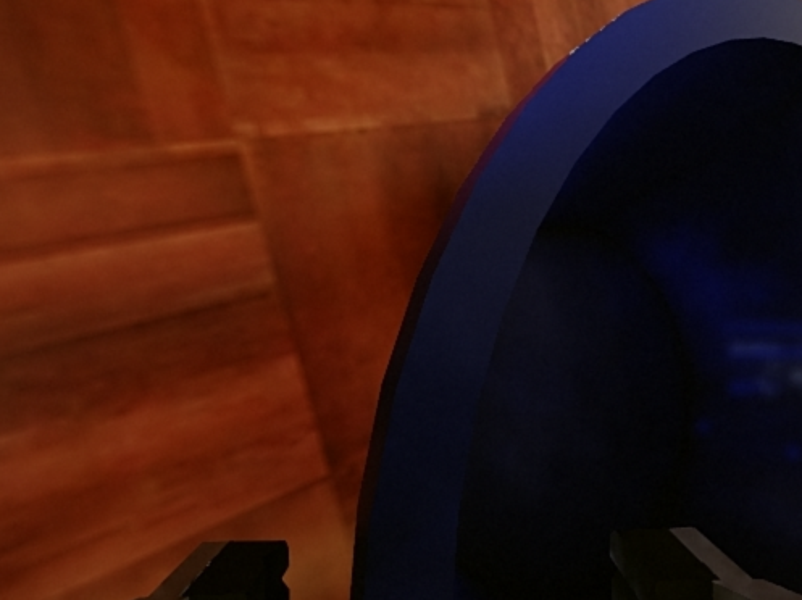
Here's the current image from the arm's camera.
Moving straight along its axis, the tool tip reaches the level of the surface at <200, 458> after 61 millimetres.
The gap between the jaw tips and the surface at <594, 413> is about 152 millimetres.
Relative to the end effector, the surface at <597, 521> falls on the right.
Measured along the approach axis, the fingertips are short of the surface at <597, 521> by 132 millimetres.
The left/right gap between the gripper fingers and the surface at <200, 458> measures 81 millimetres to the left.
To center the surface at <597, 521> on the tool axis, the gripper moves 76 millimetres to the right and 59 millimetres down.
